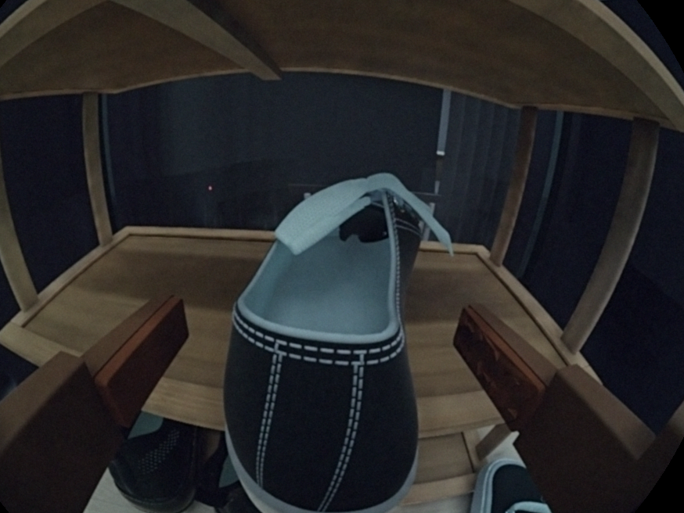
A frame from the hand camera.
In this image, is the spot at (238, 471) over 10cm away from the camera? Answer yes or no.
No.

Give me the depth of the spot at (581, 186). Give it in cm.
119.0cm.

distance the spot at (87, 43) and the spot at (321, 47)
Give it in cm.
14.0cm.

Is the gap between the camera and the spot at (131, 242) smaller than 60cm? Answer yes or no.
Yes.

